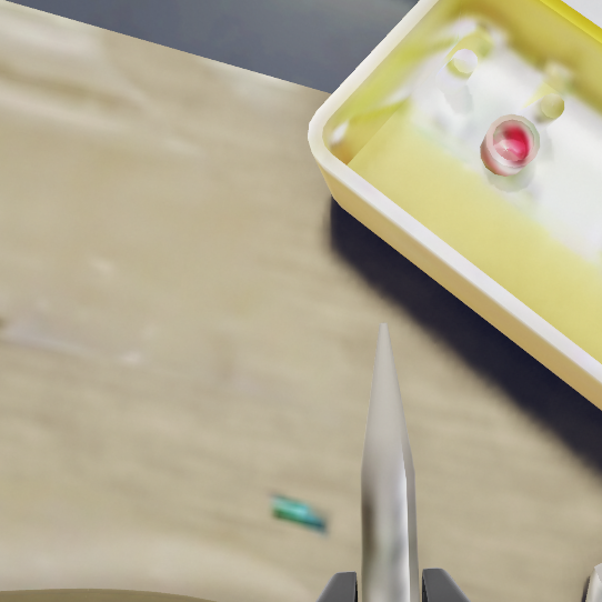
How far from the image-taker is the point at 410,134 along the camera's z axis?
163mm

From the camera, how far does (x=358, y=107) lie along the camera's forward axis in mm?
145

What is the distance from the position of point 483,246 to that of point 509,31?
46 mm

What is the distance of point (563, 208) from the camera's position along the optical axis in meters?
0.160

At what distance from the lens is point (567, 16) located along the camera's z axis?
5.45 inches

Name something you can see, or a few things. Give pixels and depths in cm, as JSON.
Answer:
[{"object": "small pinkish cap", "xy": [511, 142], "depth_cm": 15.9}]

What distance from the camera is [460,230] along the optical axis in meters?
0.160

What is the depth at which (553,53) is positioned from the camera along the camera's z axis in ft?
0.496

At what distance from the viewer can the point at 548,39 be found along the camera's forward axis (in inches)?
5.83

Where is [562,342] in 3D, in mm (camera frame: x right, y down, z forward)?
(47, 7, 132)

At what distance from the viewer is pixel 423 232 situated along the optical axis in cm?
13.6

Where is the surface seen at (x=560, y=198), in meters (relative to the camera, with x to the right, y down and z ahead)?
(0.057, -0.023, 0.160)
